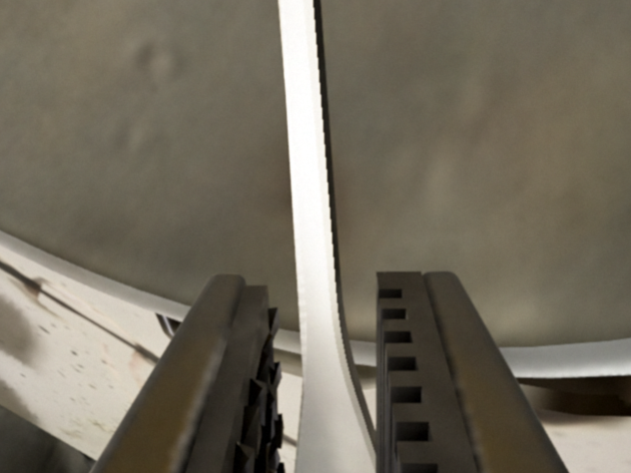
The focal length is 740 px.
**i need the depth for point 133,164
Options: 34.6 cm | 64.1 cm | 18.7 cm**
18.7 cm

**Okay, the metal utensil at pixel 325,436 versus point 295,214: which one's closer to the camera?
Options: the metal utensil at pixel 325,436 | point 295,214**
point 295,214

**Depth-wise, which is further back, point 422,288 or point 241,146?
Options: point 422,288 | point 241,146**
point 241,146

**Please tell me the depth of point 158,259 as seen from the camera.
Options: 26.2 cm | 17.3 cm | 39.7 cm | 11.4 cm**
17.3 cm

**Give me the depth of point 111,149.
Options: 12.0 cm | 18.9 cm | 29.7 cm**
18.9 cm

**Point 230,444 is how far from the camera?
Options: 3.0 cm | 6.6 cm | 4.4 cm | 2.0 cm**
4.4 cm

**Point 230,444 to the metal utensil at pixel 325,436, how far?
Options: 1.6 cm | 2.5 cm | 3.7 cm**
3.7 cm

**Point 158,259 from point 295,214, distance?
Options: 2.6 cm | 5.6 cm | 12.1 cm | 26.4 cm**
12.1 cm

